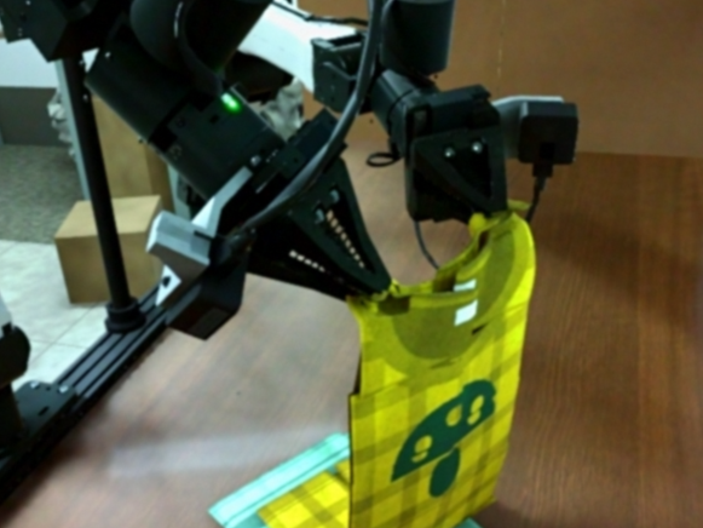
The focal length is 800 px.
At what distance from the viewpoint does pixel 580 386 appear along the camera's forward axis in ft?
2.968

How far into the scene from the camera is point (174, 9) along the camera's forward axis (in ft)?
1.235

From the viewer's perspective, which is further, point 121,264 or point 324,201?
point 121,264

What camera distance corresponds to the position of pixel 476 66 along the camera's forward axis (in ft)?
5.078

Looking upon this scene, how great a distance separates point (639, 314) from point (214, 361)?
54.3 centimetres

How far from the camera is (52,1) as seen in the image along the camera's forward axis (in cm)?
40.8

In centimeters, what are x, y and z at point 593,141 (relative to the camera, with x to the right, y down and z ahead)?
(46.5, -23.6, 154.1)

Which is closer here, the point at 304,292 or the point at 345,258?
the point at 345,258

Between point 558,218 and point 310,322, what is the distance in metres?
0.481

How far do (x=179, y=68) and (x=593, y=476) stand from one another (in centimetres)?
58.2

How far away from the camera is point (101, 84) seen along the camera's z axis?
426 mm

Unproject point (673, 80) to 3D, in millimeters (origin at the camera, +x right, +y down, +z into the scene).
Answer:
(582, -332, 1451)

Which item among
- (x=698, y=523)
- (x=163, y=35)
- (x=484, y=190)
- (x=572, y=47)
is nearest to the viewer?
(x=163, y=35)

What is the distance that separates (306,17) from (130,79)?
1.269 feet

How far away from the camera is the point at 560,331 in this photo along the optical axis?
1.006m

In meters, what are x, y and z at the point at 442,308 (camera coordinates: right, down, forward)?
(0.055, 0.027, 0.489)

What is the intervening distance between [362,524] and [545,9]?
1166 mm

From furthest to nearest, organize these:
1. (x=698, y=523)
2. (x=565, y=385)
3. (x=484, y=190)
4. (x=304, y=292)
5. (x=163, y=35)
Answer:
1. (x=304, y=292)
2. (x=565, y=385)
3. (x=698, y=523)
4. (x=484, y=190)
5. (x=163, y=35)

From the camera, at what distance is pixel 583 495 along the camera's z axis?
758 millimetres

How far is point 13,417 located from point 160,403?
0.566 feet

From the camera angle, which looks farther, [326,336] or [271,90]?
[326,336]

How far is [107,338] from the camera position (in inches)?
40.41

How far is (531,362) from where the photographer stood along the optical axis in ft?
3.118
